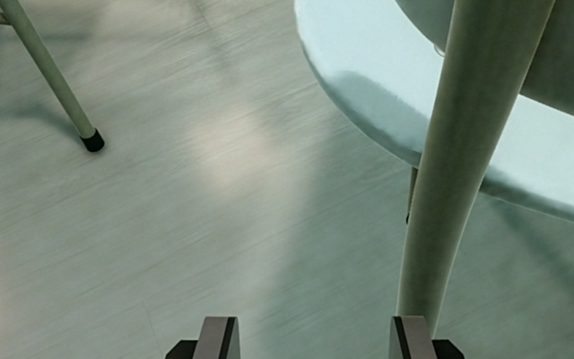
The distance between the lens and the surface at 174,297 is 74 cm.
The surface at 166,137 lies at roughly 88 cm from the camera.
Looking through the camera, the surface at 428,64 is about 26 cm away.
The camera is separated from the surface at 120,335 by 72 cm.
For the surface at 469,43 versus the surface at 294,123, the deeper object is the surface at 294,123.
